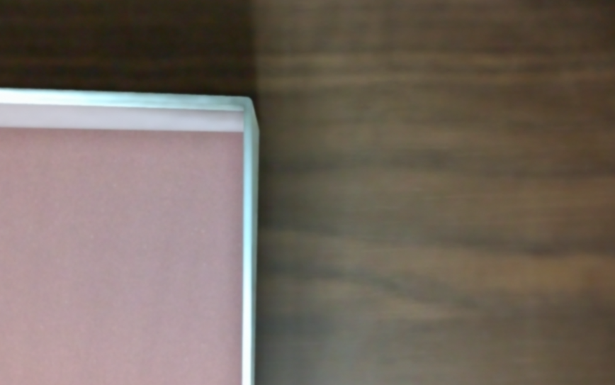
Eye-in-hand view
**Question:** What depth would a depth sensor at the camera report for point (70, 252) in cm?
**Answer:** 24.8

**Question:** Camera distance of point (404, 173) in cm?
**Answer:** 25.6

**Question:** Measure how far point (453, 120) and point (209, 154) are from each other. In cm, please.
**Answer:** 8.2

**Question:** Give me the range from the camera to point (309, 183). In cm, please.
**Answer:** 25.4

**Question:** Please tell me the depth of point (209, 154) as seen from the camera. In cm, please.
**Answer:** 24.9

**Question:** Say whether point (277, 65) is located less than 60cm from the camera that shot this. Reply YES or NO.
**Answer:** YES

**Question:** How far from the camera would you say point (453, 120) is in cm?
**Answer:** 25.6

